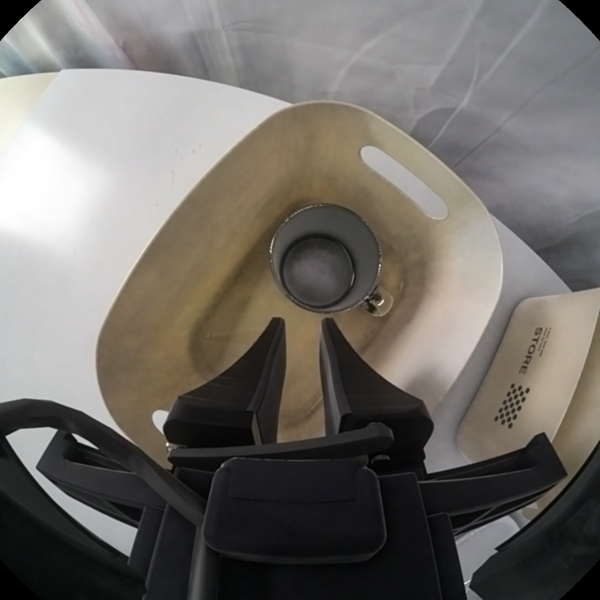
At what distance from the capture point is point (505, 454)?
60 mm

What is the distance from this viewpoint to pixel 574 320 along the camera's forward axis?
0.541 feet

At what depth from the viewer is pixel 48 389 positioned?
0.859 feet

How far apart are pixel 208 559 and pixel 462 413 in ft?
1.15

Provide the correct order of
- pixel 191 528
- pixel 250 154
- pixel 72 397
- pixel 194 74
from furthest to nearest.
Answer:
pixel 194 74 > pixel 72 397 > pixel 250 154 > pixel 191 528

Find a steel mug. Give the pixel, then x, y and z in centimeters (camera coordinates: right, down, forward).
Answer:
(309, 262), at (0.9, -3.8, 27.1)

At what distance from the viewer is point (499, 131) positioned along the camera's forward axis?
0.22 metres

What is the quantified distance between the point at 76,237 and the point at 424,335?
412 mm

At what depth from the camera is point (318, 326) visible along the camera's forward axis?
271 mm

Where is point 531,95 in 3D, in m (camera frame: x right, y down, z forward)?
(0.235, -0.207, 0.147)

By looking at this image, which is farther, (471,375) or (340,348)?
(471,375)

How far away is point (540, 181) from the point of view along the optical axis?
0.23 m

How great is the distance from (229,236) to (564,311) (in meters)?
0.33

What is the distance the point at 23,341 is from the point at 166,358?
31.6 cm

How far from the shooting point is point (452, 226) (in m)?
0.17

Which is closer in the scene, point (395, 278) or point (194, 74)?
point (395, 278)

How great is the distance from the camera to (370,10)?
0.499ft

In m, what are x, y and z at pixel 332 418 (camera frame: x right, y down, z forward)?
(0.009, 0.035, 0.075)
